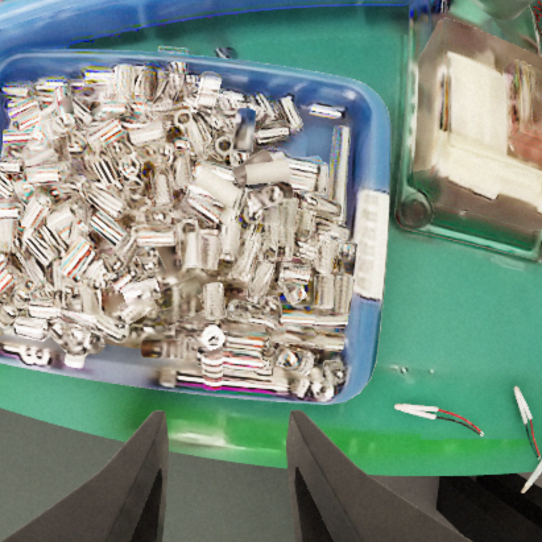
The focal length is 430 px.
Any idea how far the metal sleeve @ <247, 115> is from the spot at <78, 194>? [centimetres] Just about 8.9 centimetres.
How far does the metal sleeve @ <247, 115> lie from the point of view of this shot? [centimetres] Its depth is about 18.5 centimetres.
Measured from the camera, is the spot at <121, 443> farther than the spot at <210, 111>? yep
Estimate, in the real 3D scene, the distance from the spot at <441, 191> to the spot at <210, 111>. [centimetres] ~12.1 centimetres
